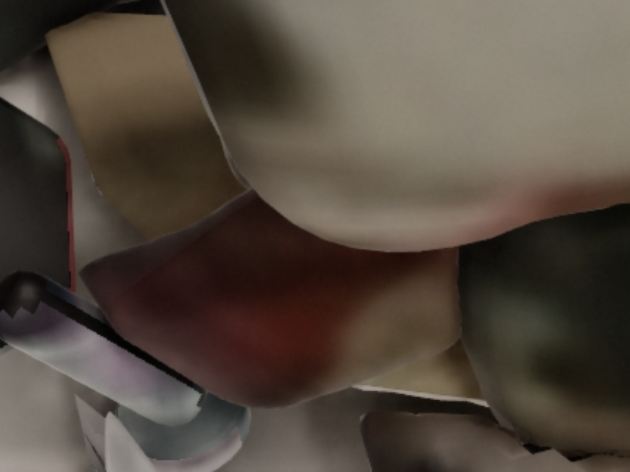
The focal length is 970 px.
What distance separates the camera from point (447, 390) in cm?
24.4

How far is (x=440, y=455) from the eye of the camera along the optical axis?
0.729ft

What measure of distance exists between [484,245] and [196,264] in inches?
2.65

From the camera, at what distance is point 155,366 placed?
24.8 centimetres

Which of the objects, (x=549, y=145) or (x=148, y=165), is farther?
(x=148, y=165)

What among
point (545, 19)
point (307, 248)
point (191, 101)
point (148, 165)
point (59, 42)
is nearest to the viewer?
point (545, 19)

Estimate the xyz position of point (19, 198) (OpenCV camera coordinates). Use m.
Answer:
(-0.076, -0.010, 0.248)

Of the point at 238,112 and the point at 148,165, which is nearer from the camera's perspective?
the point at 238,112

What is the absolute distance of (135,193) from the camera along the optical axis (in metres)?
0.30

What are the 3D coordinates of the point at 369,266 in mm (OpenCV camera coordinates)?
(13, 7, 225)

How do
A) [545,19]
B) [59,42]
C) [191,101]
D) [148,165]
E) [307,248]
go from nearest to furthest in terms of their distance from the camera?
[545,19] < [307,248] < [148,165] < [191,101] < [59,42]

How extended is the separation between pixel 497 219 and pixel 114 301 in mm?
98

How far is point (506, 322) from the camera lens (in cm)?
21.3

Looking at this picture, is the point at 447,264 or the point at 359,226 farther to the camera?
the point at 447,264

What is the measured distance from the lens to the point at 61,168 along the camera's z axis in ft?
0.84

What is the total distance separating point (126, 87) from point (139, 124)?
2.5 cm

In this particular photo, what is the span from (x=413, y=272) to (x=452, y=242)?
3.4cm

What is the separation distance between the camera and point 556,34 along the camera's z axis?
0.601 feet

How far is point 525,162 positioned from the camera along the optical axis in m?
0.19

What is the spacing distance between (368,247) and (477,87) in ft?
0.13

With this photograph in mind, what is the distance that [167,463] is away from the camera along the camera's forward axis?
252 millimetres

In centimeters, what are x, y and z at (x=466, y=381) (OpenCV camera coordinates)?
(3.8, 3.7, 24.5)

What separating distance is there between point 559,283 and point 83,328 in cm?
11.4
